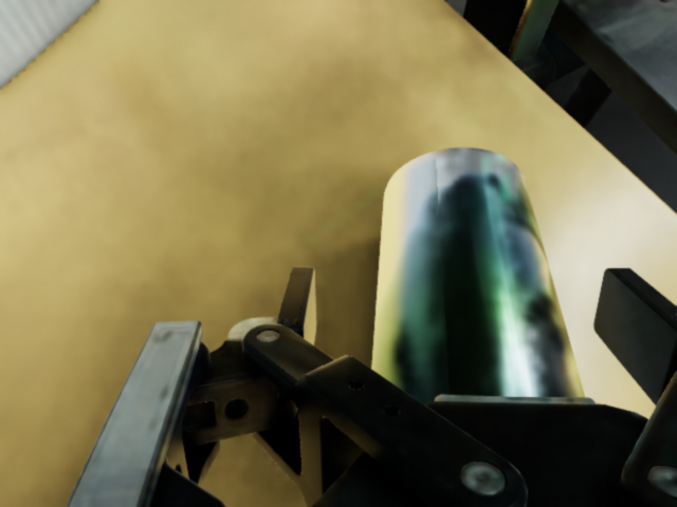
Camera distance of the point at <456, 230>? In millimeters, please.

152

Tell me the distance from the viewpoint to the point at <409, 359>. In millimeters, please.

138

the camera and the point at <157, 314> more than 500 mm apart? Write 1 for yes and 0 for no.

0

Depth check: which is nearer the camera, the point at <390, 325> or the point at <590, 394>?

point at <390, 325>

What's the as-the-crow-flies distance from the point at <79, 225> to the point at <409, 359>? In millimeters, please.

162

